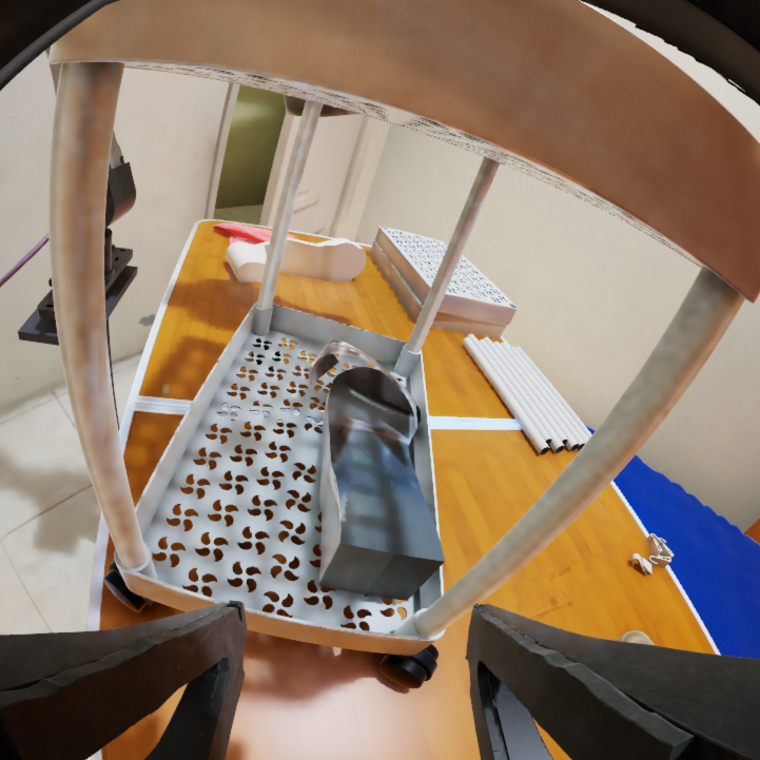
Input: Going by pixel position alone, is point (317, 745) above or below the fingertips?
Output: below
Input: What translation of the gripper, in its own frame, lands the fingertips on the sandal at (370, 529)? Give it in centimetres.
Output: right: 0.2cm, down: 3.7cm, forward: 14.1cm
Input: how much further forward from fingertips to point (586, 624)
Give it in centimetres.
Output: 21.7cm
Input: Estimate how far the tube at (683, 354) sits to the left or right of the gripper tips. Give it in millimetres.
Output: right: 89mm
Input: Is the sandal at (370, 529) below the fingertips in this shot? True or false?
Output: false
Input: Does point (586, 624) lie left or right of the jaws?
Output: right
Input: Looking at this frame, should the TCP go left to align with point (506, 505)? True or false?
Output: false
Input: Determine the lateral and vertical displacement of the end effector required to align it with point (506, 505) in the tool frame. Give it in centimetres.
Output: right: 14.5cm, down: 9.7cm
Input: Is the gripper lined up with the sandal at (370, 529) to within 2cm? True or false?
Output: false
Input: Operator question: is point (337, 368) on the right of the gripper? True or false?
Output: false
